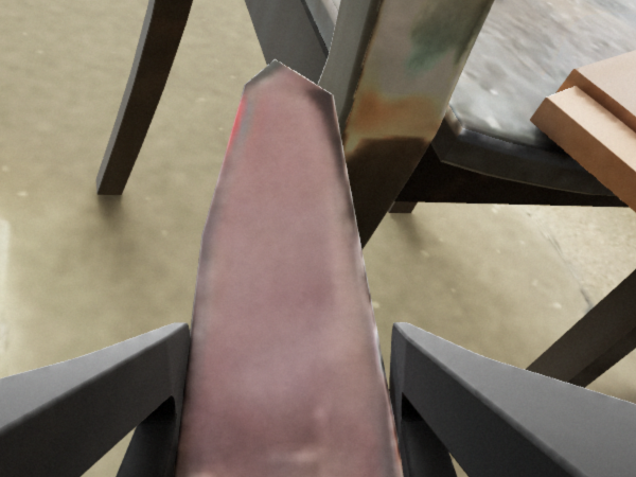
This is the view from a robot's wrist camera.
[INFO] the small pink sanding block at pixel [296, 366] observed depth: 4.4 inches
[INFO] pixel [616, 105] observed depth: 9.9 inches
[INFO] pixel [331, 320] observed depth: 4.6 inches
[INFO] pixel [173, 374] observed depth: 4.0 inches
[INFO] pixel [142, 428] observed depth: 4.0 inches
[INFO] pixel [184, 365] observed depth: 4.3 inches
